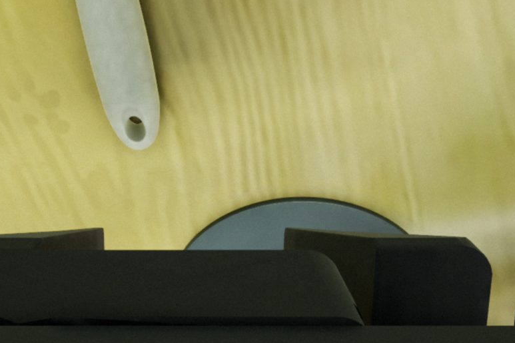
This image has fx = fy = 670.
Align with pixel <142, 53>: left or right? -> left
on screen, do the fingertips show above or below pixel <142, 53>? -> below
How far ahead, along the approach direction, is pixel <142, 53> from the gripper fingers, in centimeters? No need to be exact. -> 10
